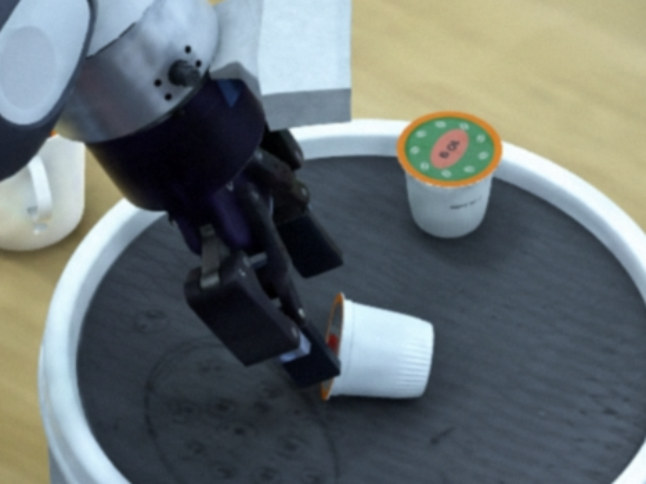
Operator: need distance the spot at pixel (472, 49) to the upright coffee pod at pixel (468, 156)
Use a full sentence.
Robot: Measured in 3D, the distance from the spot at pixel (472, 49) to the upright coffee pod at pixel (468, 156) is 0.39 meters.
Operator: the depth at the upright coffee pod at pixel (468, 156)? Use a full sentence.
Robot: Measured from the camera, the upright coffee pod at pixel (468, 156) is 2.02 meters away.
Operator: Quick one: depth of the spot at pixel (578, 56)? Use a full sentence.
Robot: From where the picture was taken, the spot at pixel (578, 56) is about 2.39 meters away.
